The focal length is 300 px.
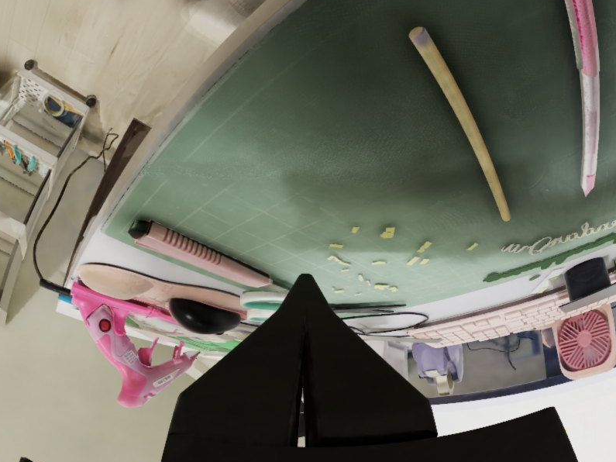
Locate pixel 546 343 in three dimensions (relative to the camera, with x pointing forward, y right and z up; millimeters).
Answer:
(482, 512, -245)

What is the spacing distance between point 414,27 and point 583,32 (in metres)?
0.056

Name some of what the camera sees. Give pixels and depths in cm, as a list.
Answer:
- pink mechanical pencil (585,48): 5.4 cm
- pink hot glue gun (136,362): 32.8 cm
- black computer mouse (194,317): 31.5 cm
- storage cart (28,92): 71.4 cm

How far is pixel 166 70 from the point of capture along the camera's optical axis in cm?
80.8

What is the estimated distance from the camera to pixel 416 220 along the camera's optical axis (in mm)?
163

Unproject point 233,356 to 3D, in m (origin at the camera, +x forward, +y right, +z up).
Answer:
(0.056, -0.015, -0.025)

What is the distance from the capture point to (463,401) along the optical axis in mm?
511

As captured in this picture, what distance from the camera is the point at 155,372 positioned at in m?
0.342

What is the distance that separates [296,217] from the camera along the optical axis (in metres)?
0.164

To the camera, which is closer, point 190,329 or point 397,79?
point 397,79

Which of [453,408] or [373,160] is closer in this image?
[373,160]

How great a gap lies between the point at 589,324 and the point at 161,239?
596 millimetres

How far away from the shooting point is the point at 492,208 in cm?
14.9

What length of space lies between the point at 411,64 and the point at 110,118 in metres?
1.257

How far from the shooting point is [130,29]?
0.659 meters

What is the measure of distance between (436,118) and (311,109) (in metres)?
0.046

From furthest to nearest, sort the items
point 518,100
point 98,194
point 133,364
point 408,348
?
point 98,194, point 408,348, point 133,364, point 518,100

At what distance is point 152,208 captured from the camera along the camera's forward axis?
0.159 metres
